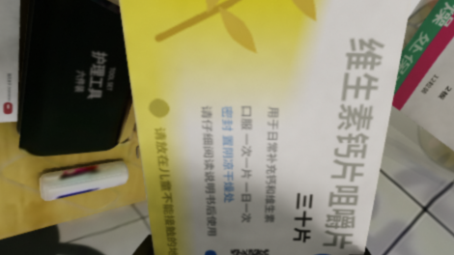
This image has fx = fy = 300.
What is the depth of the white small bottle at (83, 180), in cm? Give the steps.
True size ≈ 2.9 cm
Edges: (81, 167), (86, 192)
Size in the image = √((86 − 81)² + (192 − 167)²) = 25 px
Depth = focal length × true size ÷ size in the image = 300 × 2.9 ÷ 25 = 34.8 cm
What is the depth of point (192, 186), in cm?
7.8
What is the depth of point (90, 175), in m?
0.341
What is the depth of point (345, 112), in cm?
7.2
